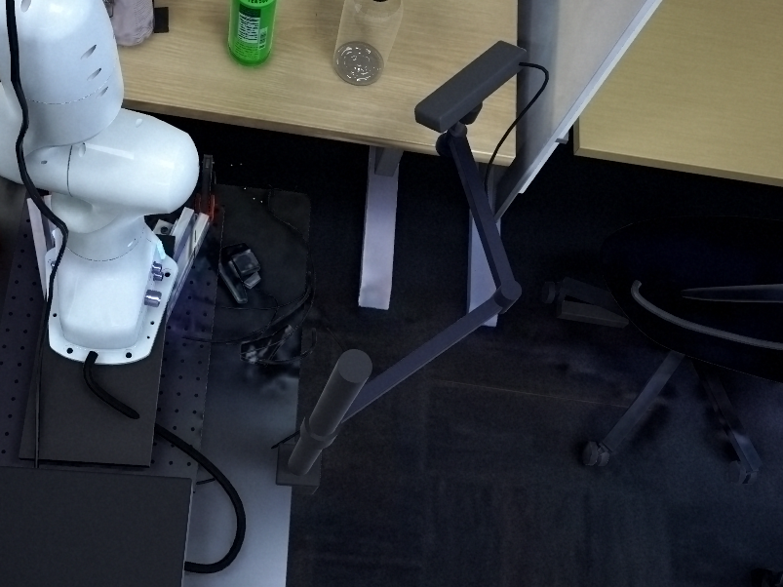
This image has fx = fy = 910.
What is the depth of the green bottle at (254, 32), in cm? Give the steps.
Actual size ≈ 6.6 cm
Edge pixels: (229, 31), (272, 34)
Apparent size = √((272 - 229)² + (34 - 31)²) = 43 px
Depth = focal length · actual size / apparent size = 910 · 6.6 / 43 = 139.7 cm
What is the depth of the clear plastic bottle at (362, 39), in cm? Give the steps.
Actual size ≈ 8.6 cm
Edge pixels: (337, 35), (392, 45)
Apparent size = √((392 - 337)² + (45 - 35)²) = 56 px
Depth = focal length · actual size / apparent size = 910 · 8.6 / 56 = 139.8 cm
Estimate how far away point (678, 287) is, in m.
1.829
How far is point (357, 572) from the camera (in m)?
2.010
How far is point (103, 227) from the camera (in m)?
1.073
